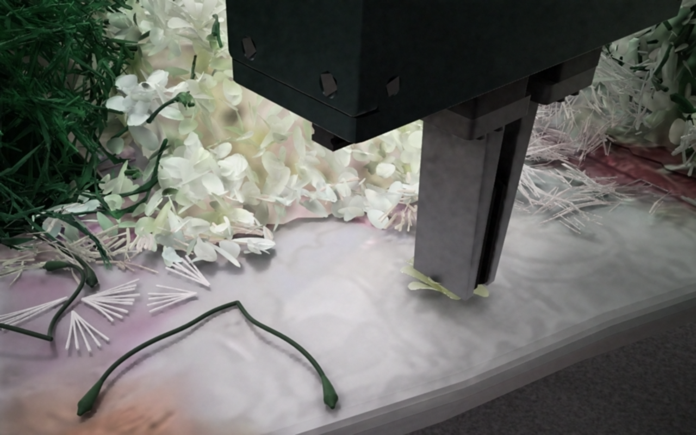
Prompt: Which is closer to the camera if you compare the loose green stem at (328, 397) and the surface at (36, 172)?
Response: loose green stem at (328, 397)

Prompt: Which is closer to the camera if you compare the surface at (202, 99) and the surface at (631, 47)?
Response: surface at (202, 99)

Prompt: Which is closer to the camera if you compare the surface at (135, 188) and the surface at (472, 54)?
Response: surface at (472, 54)

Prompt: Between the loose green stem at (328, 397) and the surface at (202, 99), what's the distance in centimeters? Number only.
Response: 16.4

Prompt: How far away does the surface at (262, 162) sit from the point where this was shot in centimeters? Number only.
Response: 29.4

